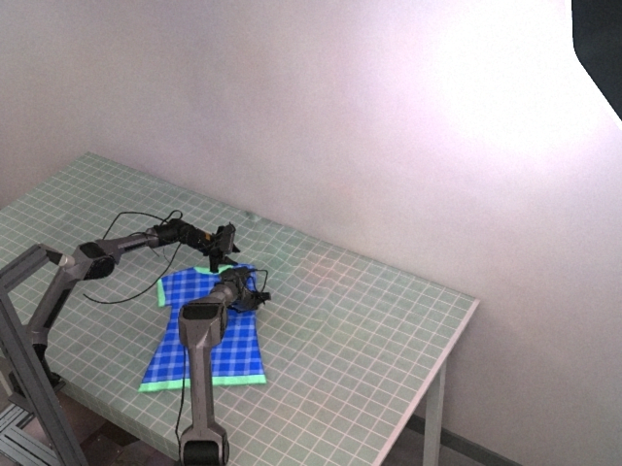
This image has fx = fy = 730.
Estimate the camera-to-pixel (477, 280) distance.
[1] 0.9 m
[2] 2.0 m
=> 2
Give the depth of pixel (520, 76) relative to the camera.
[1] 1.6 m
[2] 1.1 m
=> 1
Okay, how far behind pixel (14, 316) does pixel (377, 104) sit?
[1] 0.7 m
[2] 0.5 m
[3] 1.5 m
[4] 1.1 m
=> 2
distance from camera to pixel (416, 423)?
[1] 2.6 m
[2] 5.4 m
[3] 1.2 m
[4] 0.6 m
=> 1
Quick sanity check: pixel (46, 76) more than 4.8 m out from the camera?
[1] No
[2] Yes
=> 1
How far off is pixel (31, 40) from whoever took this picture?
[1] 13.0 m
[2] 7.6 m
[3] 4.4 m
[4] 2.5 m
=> 4
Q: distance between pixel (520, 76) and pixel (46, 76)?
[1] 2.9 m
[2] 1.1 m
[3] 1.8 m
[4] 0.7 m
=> 3
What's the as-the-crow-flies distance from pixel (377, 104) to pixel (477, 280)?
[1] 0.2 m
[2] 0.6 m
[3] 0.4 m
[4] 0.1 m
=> 2
